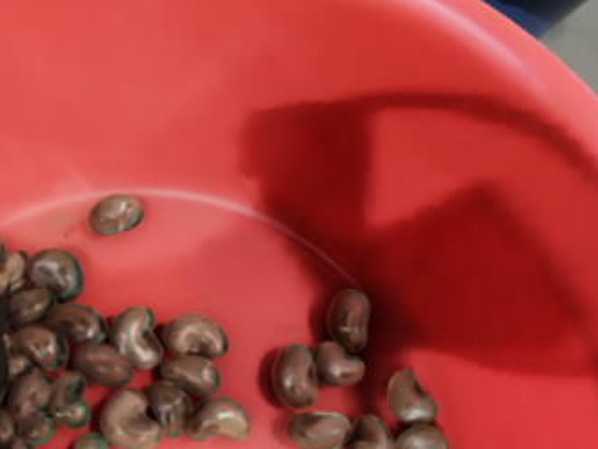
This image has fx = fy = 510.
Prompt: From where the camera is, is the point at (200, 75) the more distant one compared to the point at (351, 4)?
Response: Yes.

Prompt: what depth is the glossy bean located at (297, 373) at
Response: 24.0 cm.

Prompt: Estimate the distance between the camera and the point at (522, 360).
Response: 21.0 cm.

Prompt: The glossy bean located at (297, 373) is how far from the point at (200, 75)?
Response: 15.1 cm.

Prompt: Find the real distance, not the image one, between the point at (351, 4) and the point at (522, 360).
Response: 16.5 cm.

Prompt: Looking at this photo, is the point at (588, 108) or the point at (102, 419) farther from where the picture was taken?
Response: The point at (102, 419).

